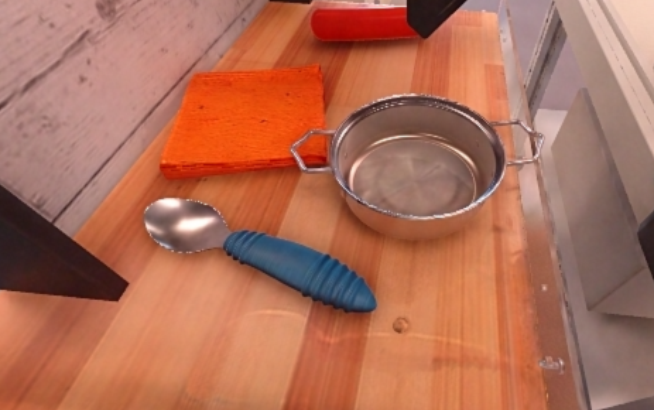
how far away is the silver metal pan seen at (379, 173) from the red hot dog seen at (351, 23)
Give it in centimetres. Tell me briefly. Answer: ~16.4 cm
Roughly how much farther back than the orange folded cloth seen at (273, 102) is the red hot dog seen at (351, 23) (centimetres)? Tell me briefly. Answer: Depth difference is 4.1 cm.
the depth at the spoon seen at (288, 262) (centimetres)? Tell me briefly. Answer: The depth is 16.6 cm.
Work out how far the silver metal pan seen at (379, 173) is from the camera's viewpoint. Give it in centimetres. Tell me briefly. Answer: About 21.2 cm.
